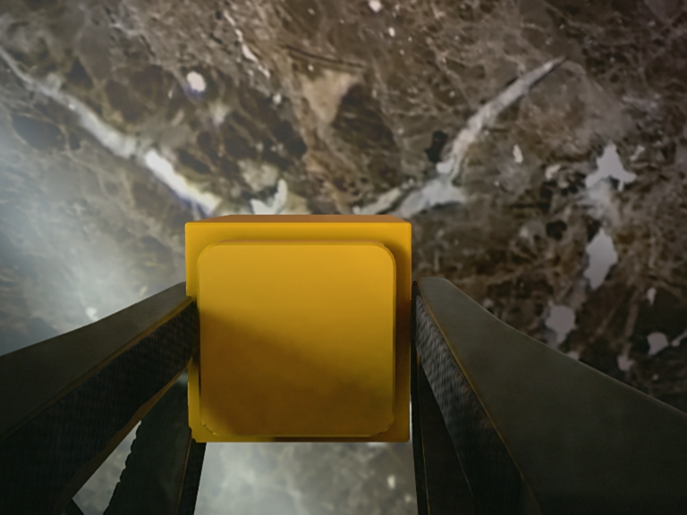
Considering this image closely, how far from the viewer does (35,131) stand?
19.2 centimetres

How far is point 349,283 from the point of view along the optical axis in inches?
3.66

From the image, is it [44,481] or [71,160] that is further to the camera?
[71,160]

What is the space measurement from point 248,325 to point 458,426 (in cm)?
3.9

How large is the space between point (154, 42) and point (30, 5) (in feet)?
0.114

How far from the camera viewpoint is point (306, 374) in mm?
94

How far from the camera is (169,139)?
0.629ft

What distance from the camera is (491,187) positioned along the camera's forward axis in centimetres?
19.2

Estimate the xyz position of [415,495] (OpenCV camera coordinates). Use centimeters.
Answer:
(2.0, 6.7, 19.6)

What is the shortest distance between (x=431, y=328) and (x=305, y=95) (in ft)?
0.408

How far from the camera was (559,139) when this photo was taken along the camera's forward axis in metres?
0.191

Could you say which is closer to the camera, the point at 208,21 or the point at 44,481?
the point at 44,481

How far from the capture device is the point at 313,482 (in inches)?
7.73

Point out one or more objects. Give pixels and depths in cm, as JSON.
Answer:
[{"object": "yellow toy brick", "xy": [334, 280], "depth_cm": 9.3}]

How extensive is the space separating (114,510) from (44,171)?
12.7 centimetres

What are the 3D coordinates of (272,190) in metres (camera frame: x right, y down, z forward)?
(-0.020, -0.018, 0.192)

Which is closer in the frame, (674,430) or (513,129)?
(674,430)

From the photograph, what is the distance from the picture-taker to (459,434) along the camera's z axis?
0.201 ft
